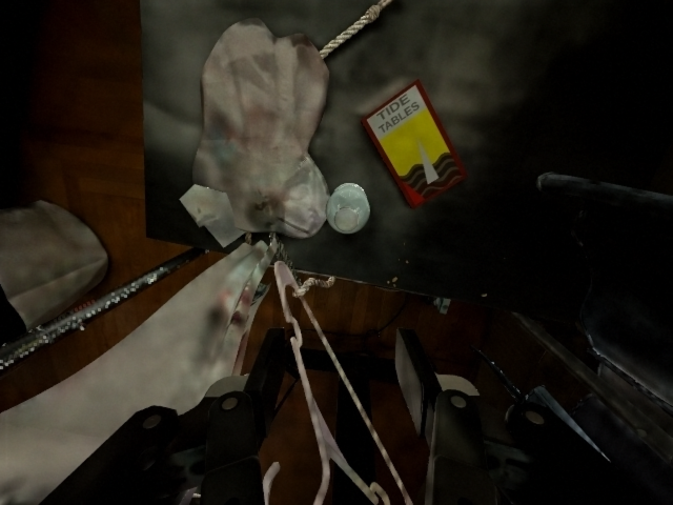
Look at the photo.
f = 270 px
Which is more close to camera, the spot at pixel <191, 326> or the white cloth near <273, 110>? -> spot at pixel <191, 326>
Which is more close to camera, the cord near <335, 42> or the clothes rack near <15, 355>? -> clothes rack
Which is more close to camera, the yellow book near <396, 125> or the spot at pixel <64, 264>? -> yellow book near <396, 125>
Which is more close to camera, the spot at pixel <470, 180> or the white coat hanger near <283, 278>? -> white coat hanger near <283, 278>
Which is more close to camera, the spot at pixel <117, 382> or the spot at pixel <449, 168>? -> spot at pixel <117, 382>
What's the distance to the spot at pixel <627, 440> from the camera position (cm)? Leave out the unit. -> 38.8
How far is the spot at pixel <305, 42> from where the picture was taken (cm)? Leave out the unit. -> 42.6
